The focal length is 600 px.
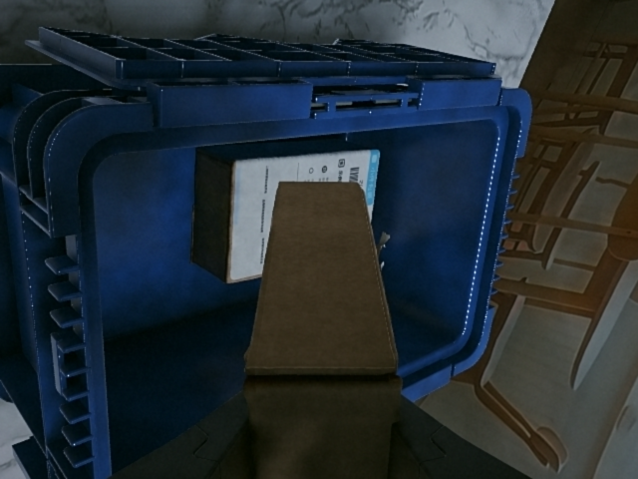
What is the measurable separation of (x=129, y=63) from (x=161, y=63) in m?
0.013

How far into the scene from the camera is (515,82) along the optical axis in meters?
0.621

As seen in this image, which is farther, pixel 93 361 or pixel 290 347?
pixel 93 361

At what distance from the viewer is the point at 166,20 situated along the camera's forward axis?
358 mm

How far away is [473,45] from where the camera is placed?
556 millimetres

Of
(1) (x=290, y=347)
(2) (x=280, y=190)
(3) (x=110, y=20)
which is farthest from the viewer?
(3) (x=110, y=20)

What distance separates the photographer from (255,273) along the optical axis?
1.299 feet

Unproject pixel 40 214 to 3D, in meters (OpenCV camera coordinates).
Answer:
(-0.102, -0.009, 0.221)

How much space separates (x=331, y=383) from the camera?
12.4 centimetres

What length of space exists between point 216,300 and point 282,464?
314 millimetres

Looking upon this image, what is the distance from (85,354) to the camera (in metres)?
0.227

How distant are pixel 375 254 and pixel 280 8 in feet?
0.952

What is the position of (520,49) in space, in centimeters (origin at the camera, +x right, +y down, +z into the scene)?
(20.4, -19.2, 60.8)

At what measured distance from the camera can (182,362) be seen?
375mm

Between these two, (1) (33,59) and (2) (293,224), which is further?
(1) (33,59)

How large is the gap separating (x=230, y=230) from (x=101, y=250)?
0.080m

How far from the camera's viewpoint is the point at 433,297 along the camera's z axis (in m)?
0.446
